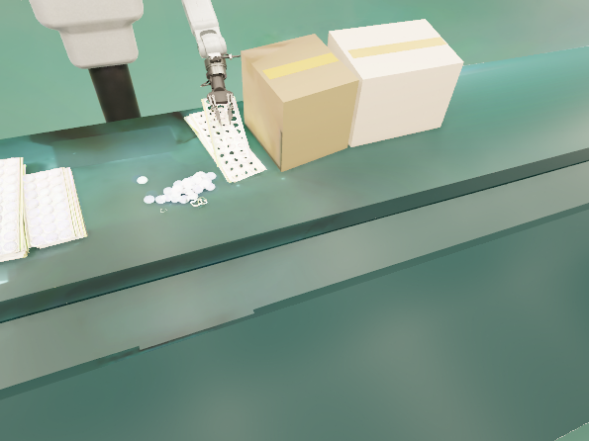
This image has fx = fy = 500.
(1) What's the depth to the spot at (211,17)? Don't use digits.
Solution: One hundred eighty-eight centimetres
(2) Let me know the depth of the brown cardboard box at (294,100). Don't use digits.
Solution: One hundred fifty-three centimetres
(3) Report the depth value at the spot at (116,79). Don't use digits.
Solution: One hundred eighty-eight centimetres
